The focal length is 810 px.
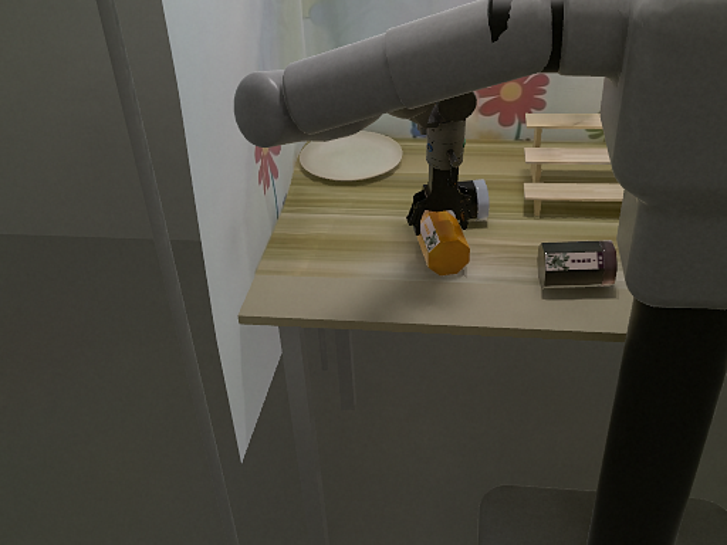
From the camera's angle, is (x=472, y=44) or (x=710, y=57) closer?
(x=710, y=57)

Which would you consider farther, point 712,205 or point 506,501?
point 506,501

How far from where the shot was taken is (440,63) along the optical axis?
0.84 metres

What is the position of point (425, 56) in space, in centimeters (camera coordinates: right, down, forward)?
(6.4, -22.5, 84.2)

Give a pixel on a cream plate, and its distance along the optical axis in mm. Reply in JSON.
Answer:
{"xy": [367, 161], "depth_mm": 1669}

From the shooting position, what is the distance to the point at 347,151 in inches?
67.23

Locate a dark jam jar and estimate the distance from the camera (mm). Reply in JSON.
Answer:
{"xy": [588, 257], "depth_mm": 1263}

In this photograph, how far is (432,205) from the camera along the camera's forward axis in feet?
4.28

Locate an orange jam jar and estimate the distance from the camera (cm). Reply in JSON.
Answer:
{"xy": [439, 233], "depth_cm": 132.4}

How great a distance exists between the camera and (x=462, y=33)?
32.59 inches

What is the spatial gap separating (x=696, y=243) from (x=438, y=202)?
49.4cm

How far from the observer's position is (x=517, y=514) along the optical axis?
1.54 metres

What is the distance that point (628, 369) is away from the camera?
1068 mm

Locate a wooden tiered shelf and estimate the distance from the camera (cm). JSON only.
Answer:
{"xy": [595, 153], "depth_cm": 148.3}

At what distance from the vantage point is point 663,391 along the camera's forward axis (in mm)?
1030

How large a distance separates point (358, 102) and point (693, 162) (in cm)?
35.0

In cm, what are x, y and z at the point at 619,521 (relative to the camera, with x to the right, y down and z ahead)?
(38.1, 37.1, 120.6)

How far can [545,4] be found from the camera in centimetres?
80.5

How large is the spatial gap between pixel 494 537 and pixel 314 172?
78.1 cm

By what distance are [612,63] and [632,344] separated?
15.49 inches
